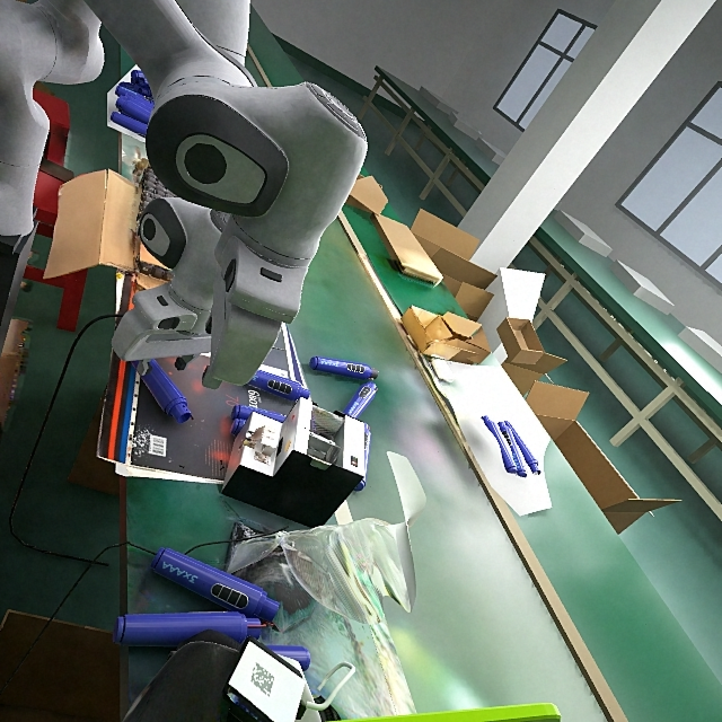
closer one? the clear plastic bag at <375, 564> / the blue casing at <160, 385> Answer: the clear plastic bag
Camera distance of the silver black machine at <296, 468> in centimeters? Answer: 85.9 centimeters
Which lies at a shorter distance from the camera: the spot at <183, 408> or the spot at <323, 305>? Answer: the spot at <183, 408>
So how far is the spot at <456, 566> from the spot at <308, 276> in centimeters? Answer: 93.0 centimeters
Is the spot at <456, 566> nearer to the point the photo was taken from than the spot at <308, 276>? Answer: yes
